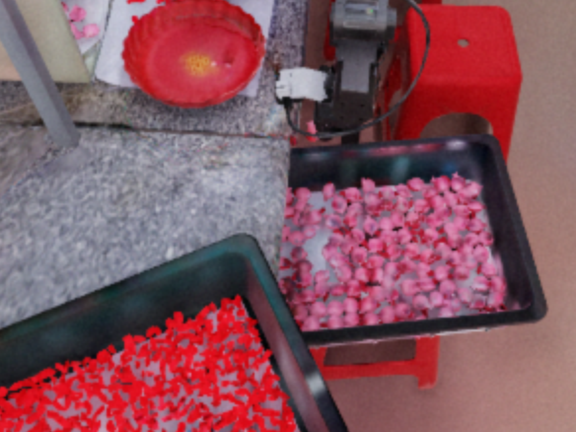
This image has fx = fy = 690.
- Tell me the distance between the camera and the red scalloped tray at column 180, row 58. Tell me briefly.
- Looks like 1.29 m.
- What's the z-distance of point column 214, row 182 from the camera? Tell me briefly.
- That's 1.16 m.
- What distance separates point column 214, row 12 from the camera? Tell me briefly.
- The depth is 1.32 m.
